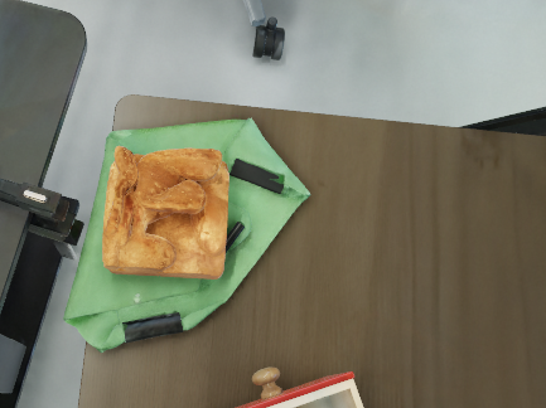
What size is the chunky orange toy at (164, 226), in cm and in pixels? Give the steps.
Actual span ≈ 10.7 cm
Endpoints: (162, 276), (169, 150)
Span in pixels = √((169 − 162)² + (276 − 150)²) = 126 px
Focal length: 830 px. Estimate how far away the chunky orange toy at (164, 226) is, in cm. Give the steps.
Distance = focal length × actual span ÷ span in pixels = 830 × 10.7 ÷ 126 = 70.5 cm
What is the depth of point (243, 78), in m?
1.57
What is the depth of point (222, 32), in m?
1.60
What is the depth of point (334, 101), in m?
1.56
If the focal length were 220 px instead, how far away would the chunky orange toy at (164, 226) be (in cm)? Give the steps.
Distance = focal length × actual span ÷ span in pixels = 220 × 10.7 ÷ 126 = 18.7 cm
